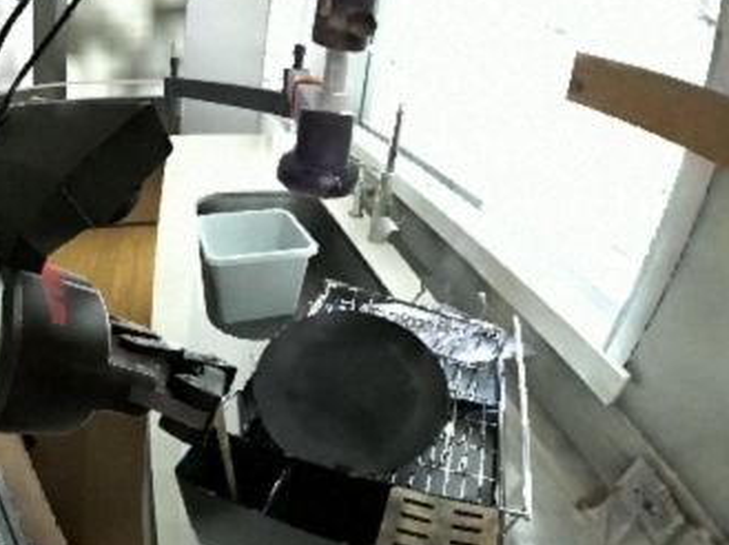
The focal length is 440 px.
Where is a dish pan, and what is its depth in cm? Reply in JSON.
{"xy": [249, 282], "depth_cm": 108.0}
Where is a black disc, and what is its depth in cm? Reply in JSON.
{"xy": [313, 371], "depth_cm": 52.0}
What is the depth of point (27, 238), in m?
0.119
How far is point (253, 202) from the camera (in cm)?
140.9
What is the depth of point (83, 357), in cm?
14.7
